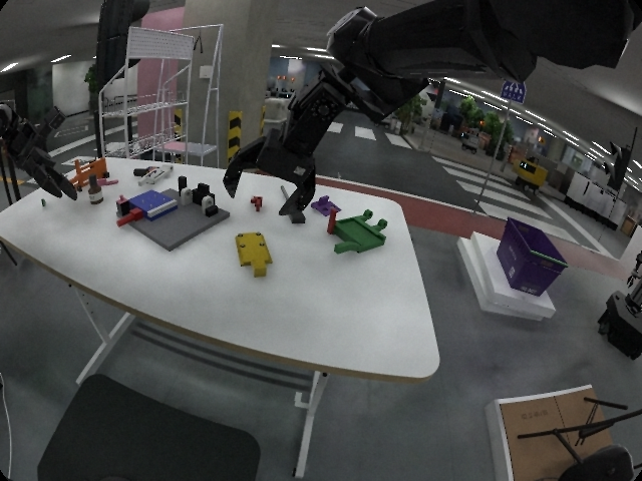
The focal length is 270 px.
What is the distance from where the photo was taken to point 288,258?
19.24 inches

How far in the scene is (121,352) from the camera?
95.0 cm

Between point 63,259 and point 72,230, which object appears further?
point 72,230

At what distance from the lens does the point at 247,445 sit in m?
0.544

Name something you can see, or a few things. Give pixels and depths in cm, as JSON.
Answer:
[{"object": "wire rack", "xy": [161, 41], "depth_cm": 119.2}, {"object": "purple crate", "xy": [536, 254], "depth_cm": 139.2}, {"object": "green angular plate", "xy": [355, 239], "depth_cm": 53.5}, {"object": "white metal rack", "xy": [194, 150], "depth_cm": 209.7}, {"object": "blue rectangular block", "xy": [157, 203], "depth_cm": 52.0}]

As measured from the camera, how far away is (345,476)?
2.347 feet

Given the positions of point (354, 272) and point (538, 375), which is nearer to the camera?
point (354, 272)

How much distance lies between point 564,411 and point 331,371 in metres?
1.528

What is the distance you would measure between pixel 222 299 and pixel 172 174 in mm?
572

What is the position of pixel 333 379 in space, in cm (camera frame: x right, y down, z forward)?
(5.5, 60.8, 108.5)

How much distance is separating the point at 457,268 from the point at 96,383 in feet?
7.570

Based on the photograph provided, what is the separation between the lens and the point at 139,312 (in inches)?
12.72

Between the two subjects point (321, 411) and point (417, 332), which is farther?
point (321, 411)

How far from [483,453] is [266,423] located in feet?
3.090

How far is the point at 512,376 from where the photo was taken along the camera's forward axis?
44.44 inches

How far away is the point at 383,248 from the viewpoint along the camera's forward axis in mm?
568

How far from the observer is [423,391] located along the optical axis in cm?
106.3

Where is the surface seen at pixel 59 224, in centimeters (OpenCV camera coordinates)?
(-62.6, -3.7, 43.7)
